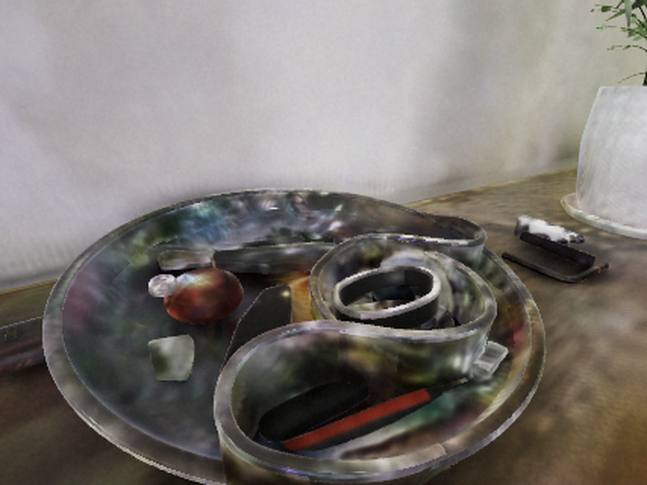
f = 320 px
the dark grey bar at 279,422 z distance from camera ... 12.9 cm
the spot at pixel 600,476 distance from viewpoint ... 13.4 cm
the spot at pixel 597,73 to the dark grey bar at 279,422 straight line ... 90.1 cm
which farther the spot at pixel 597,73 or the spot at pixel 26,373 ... the spot at pixel 597,73
